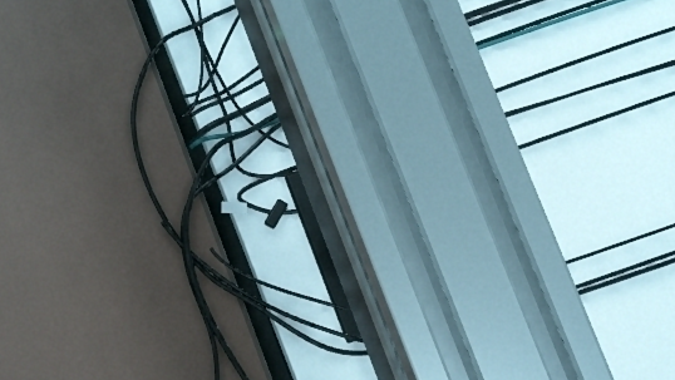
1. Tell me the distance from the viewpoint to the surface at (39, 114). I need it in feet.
5.8 feet
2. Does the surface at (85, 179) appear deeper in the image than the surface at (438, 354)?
yep
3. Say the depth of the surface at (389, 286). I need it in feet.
2.0 feet
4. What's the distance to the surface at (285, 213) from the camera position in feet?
5.8 feet
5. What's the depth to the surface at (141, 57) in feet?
5.9 feet
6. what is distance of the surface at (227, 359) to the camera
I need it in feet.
5.7 feet
